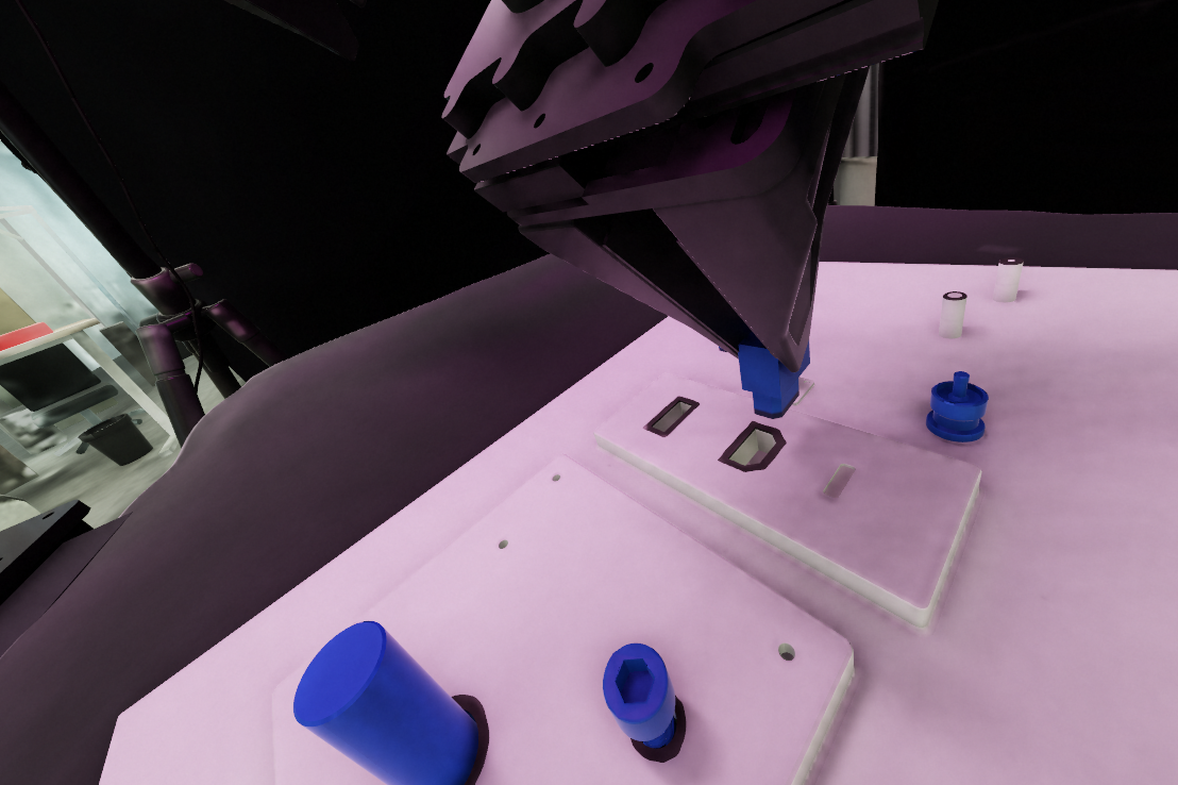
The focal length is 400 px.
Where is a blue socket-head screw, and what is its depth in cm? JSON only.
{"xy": [644, 716], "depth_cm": 7.2}
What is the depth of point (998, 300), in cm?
18.6
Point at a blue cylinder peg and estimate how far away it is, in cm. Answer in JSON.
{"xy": [425, 763], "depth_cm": 7.8}
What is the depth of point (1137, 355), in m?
0.140
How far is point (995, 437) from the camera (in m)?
0.129
